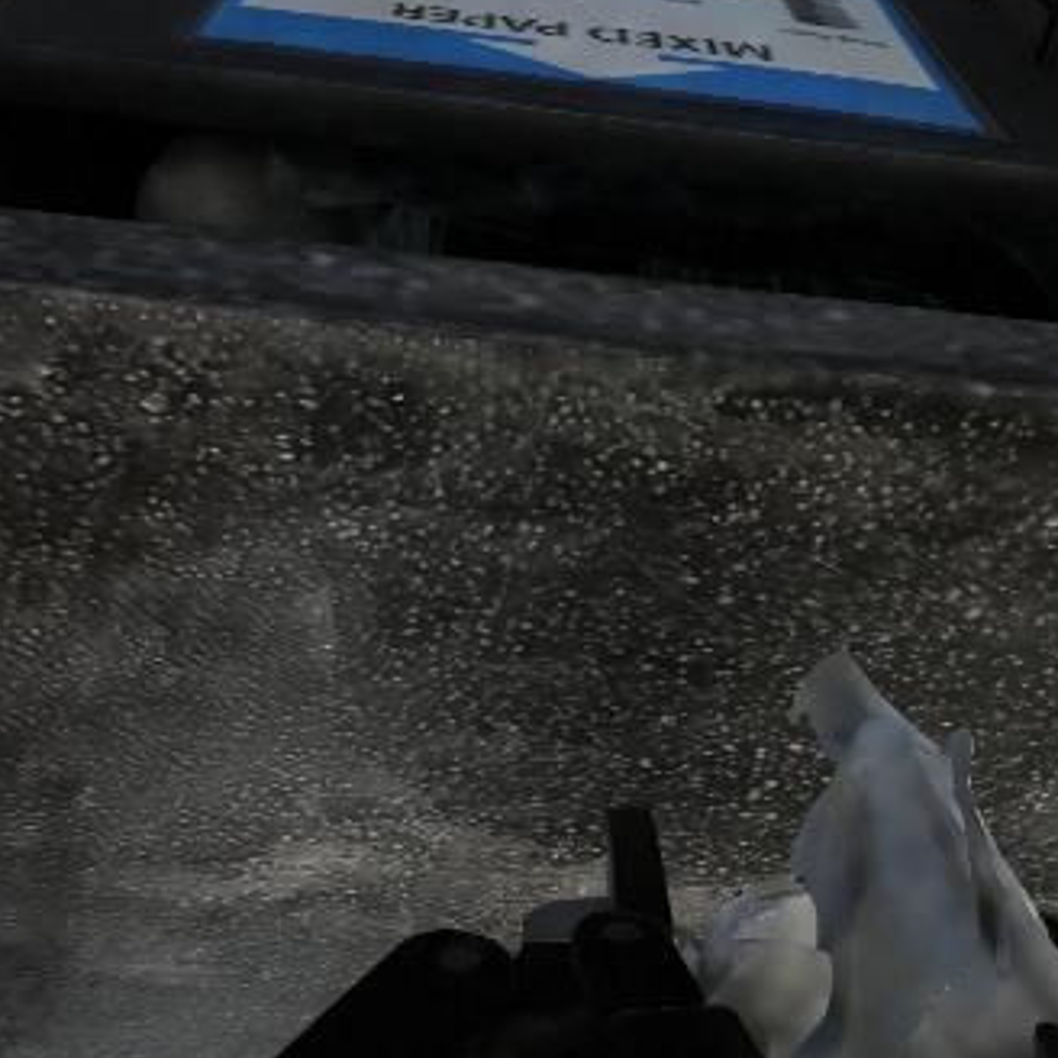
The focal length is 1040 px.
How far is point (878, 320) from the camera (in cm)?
23.9
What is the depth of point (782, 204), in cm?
40.9
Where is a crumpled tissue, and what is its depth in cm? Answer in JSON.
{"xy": [862, 975], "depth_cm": 11.1}
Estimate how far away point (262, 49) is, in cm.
35.6
